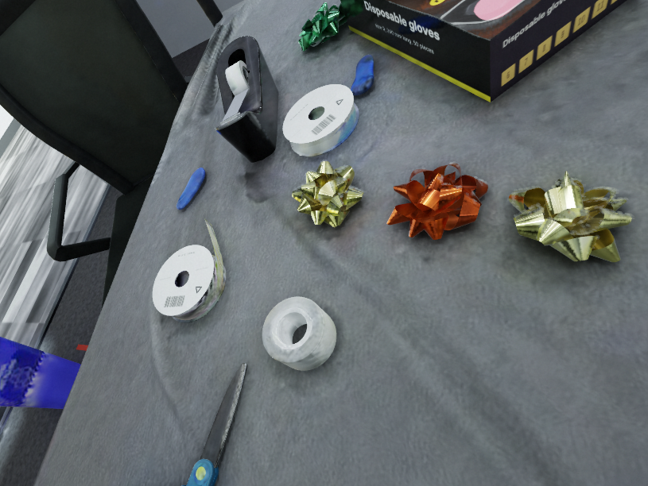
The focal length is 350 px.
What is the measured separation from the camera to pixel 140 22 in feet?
2.54

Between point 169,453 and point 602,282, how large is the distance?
34.2cm

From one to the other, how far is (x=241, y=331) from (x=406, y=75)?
31.3cm

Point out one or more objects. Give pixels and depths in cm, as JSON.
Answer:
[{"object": "gold bow", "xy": [567, 221], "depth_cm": 23.0}, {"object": "translucent tape roll", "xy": [298, 309], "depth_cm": 26.6}, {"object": "chair", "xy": [71, 65], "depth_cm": 82.5}, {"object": "white ribbon spool", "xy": [196, 269], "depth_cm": 34.3}, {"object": "orange bow", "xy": [455, 195], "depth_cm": 27.0}, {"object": "black tape dispenser", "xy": [250, 115], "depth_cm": 37.5}]

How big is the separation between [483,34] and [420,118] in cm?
7.7

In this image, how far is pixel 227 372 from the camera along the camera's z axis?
0.29 meters

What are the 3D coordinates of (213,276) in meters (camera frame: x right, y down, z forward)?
(-0.114, 0.036, 0.335)

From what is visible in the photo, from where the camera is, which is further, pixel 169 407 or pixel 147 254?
pixel 147 254

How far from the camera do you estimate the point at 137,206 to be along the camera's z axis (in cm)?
100.5

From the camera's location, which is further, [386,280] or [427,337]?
[386,280]

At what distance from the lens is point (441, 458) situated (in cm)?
20.7

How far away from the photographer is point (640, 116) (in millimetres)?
283

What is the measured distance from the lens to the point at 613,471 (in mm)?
183

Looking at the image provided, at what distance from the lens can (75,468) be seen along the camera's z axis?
295 millimetres

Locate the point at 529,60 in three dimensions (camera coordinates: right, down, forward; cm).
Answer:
(16.2, -14.4, 33.1)

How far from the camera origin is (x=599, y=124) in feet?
0.96

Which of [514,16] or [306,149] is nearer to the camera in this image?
[514,16]

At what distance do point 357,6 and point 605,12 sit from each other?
0.23 metres
